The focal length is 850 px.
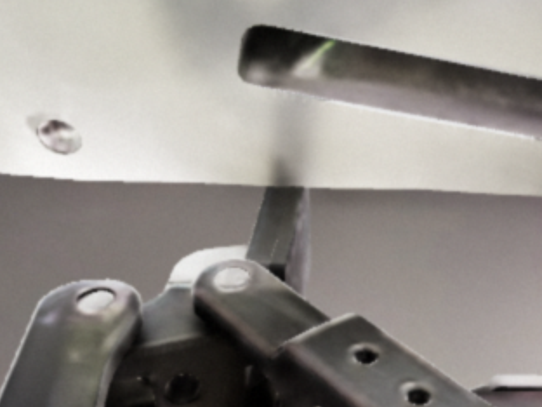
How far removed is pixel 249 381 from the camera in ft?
0.414

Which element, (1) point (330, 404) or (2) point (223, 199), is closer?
(1) point (330, 404)

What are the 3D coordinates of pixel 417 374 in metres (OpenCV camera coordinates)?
(0.017, 0.019, 0.096)

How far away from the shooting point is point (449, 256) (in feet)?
0.654

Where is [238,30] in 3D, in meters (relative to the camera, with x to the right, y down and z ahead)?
(-0.005, -0.026, 0.129)

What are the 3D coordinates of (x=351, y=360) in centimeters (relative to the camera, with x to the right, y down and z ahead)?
(0.9, 1.8, 9.8)

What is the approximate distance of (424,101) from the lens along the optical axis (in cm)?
14.1

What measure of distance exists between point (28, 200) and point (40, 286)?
3.3 cm

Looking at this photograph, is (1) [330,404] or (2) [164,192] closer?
(1) [330,404]

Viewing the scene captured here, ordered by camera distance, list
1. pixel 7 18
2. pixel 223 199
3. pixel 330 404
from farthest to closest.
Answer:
1. pixel 223 199
2. pixel 7 18
3. pixel 330 404

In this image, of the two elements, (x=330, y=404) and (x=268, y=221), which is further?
(x=268, y=221)

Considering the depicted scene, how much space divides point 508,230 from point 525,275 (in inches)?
0.69

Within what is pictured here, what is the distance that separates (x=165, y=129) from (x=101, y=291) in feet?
0.115

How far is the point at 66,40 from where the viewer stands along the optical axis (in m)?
0.135

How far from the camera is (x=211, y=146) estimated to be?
0.149m

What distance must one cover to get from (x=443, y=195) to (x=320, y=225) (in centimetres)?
2.9

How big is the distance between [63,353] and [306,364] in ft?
0.105

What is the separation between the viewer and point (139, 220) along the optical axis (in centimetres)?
20.1

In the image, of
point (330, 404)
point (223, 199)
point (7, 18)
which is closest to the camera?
point (330, 404)

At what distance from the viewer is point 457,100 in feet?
0.467

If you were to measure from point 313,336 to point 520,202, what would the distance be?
0.096m

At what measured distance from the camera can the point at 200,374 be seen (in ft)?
0.401

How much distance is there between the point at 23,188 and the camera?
19.7 cm
